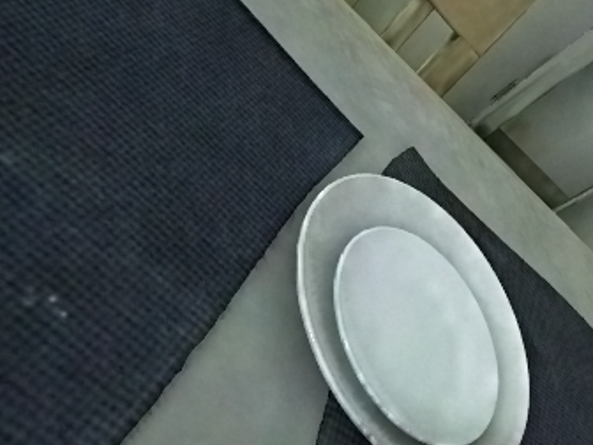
distance from the small white plate at (438, 369) to the surface at (237, 248) = 141 mm
distance from camera to the small white plate at (438, 369) = 292 mm
the surface at (551, 223) vs the surface at (487, 380) closest = The surface at (487, 380)
line length the surface at (101, 329) to the surface at (487, 380) = 231 mm
nearer to lens (the surface at (101, 329) / the surface at (57, 92)) = The surface at (101, 329)
more distant: the surface at (228, 129) or the surface at (237, 248) = The surface at (228, 129)
the surface at (189, 15) range from camera = 338 mm
estimated 3D distance, the surface at (551, 223) to the surface at (228, 129) = 423 mm
